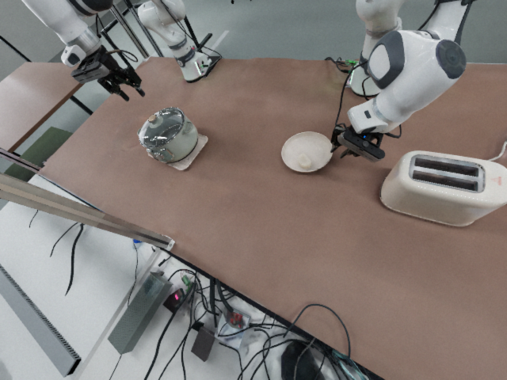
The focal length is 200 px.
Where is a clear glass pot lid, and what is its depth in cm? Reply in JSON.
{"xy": [169, 116], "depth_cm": 88.9}
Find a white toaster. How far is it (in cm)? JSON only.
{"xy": [469, 191], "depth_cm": 46.9}
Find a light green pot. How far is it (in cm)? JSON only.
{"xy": [177, 147], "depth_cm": 89.6}
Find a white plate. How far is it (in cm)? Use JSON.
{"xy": [298, 146], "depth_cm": 83.6}
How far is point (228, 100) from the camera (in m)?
1.118
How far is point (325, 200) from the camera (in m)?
0.705
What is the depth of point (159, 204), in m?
0.893
